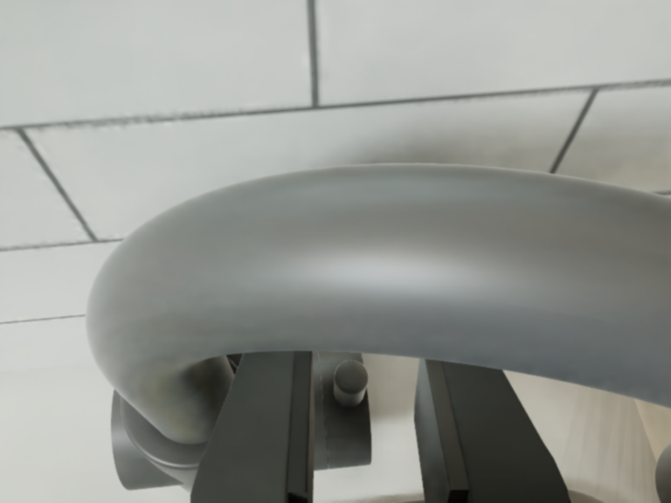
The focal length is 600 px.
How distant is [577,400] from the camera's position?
18.8cm

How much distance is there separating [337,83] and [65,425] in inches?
5.67

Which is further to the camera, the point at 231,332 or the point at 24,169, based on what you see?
the point at 24,169

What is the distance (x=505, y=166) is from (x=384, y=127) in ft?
0.098

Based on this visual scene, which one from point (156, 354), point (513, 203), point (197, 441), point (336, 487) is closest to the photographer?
point (513, 203)

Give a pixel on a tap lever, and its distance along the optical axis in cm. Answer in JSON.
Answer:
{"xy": [337, 394], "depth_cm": 13.7}

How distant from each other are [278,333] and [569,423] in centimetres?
15.2

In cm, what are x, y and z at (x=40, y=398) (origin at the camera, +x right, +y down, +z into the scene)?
(-9.2, 4.6, 18.8)

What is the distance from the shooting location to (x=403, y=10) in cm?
8.7

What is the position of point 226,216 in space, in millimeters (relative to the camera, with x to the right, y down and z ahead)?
(-11, -4, 62)

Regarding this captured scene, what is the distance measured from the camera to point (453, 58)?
0.096 m

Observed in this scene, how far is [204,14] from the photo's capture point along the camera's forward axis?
84mm

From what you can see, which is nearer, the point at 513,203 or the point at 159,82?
the point at 513,203

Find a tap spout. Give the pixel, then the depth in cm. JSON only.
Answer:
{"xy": [497, 300], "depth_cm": 5.1}

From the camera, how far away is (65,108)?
97mm

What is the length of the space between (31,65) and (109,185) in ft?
0.100

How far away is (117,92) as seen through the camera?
9.5 cm

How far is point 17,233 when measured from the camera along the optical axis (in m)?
0.126

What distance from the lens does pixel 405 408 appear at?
187mm
